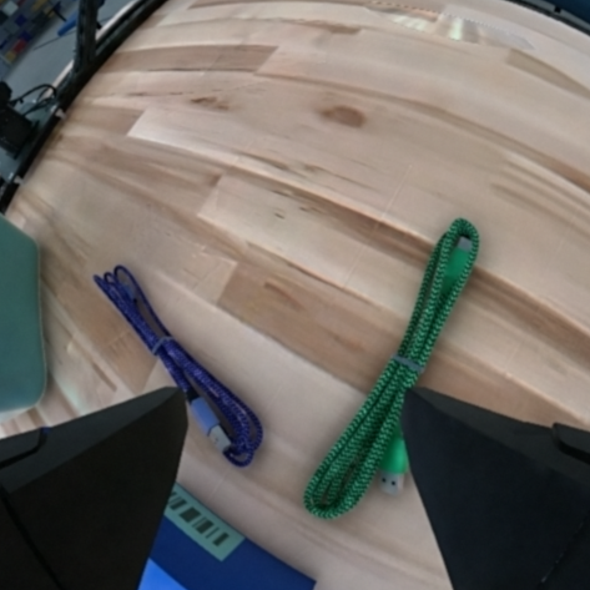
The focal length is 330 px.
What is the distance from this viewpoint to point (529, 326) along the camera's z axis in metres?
0.143

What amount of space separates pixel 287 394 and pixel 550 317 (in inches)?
5.92

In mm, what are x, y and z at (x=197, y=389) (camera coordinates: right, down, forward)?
(-58, 56, 186)

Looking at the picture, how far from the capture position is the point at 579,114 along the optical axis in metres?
0.154

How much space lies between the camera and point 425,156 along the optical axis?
0.179 metres

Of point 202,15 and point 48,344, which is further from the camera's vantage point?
point 202,15

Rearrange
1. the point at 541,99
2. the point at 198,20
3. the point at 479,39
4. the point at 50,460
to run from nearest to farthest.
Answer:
1. the point at 50,460
2. the point at 541,99
3. the point at 479,39
4. the point at 198,20

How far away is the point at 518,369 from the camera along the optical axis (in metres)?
0.140

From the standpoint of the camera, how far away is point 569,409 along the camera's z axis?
12.5 centimetres

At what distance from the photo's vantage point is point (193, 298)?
7.88 inches

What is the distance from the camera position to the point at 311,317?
177 mm

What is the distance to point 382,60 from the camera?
20.6 centimetres

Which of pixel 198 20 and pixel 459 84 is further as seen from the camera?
pixel 198 20

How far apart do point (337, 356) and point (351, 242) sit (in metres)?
0.063

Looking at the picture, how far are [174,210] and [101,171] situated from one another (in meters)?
0.122

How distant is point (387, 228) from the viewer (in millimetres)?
176

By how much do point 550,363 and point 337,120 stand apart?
19.9 cm

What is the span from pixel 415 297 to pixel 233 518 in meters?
0.164

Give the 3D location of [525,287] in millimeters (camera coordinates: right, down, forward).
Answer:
(124, -5, 147)

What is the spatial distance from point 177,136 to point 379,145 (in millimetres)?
164

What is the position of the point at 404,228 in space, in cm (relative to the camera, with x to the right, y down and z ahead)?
(6.1, -3.7, 17.3)

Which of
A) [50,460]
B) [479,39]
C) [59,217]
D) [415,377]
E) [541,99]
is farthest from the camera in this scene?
[59,217]

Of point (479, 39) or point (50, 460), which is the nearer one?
point (50, 460)
